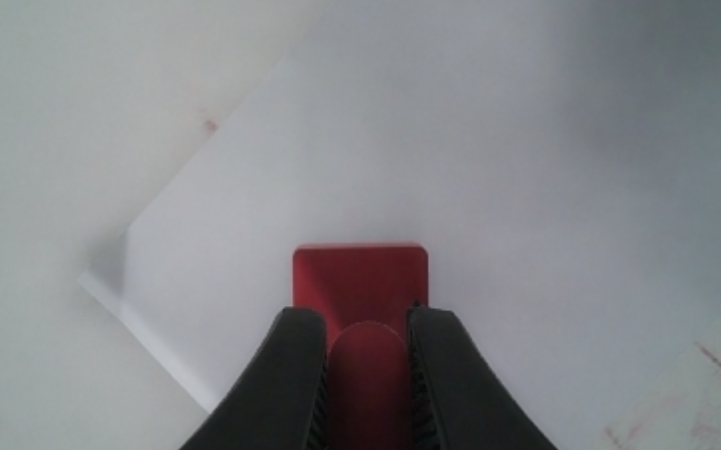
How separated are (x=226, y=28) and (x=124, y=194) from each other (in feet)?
0.135

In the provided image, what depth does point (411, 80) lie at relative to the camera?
193mm

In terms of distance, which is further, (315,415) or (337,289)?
(337,289)

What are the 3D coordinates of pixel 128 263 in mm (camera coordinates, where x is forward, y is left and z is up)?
(195, 49, -8)

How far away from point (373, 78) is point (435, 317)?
8.7cm

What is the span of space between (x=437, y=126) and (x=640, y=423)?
0.076 meters

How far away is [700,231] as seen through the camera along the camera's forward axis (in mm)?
195

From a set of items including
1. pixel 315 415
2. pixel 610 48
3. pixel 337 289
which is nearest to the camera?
pixel 315 415

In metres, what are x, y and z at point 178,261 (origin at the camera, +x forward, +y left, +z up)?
(0.196, 0.039, -0.008)

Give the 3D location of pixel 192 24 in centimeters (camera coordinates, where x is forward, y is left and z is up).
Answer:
(19.3, 3.5, 4.2)

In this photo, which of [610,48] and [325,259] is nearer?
[325,259]

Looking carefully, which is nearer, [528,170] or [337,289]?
[337,289]

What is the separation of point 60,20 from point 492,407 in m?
0.139

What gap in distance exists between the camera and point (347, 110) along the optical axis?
19.3 cm

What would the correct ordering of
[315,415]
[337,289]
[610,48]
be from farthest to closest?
[610,48] → [337,289] → [315,415]

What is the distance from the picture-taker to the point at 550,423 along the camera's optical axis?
0.198 m

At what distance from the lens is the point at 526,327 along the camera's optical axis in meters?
0.196

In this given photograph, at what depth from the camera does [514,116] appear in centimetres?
19.3

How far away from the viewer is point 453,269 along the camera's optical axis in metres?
0.196

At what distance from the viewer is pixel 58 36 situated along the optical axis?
19.4 centimetres

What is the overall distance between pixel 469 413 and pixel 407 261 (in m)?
0.050

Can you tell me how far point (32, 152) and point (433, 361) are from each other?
0.123m

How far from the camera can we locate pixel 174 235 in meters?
0.195
